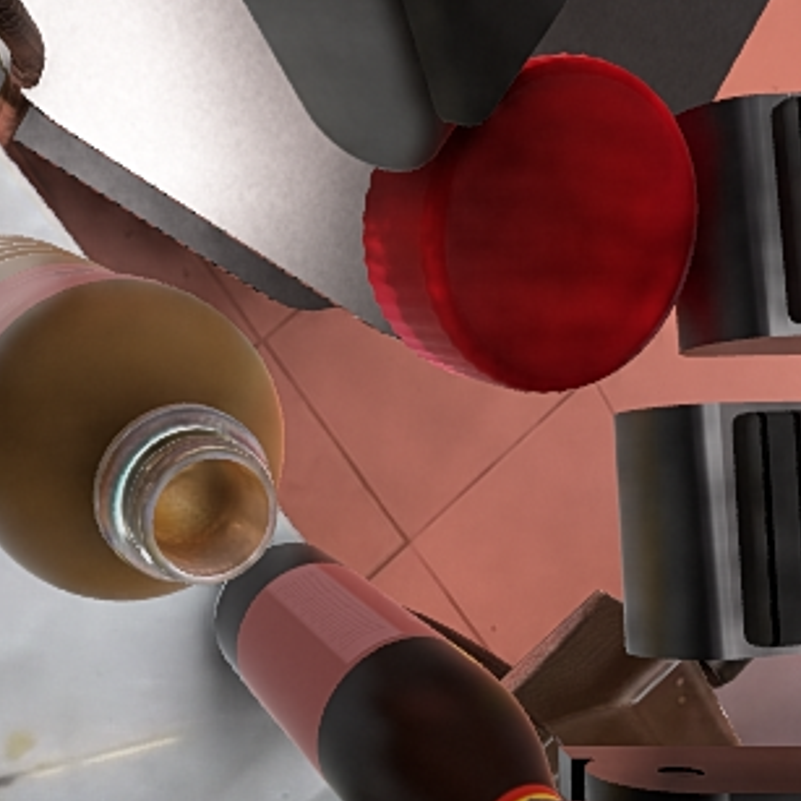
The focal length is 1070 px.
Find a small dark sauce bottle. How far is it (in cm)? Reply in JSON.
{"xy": [452, 770], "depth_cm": 33.8}
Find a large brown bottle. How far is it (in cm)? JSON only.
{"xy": [30, 379], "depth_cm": 21.4}
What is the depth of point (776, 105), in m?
0.098
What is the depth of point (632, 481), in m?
0.098
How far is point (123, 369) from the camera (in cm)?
21.1
